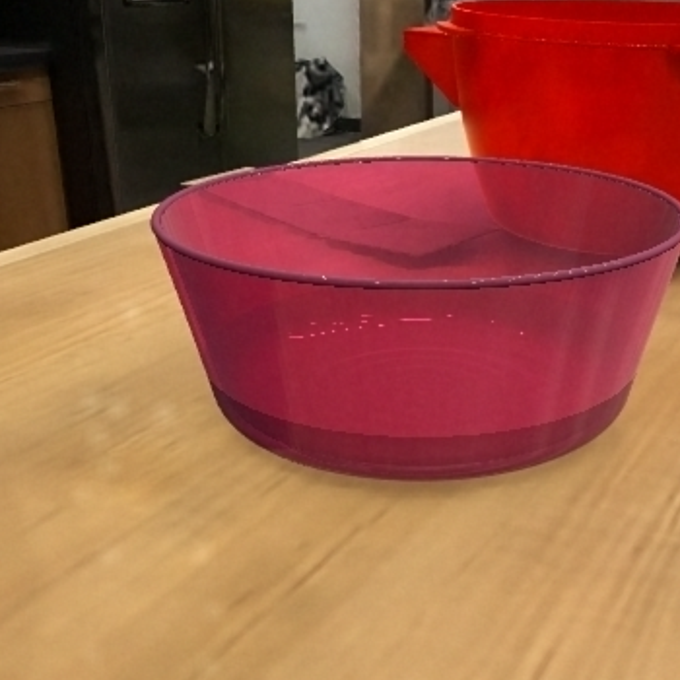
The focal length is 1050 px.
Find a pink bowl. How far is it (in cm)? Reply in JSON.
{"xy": [488, 284], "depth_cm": 18.3}
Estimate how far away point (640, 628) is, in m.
0.171
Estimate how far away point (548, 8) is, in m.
0.439
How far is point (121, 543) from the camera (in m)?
0.195
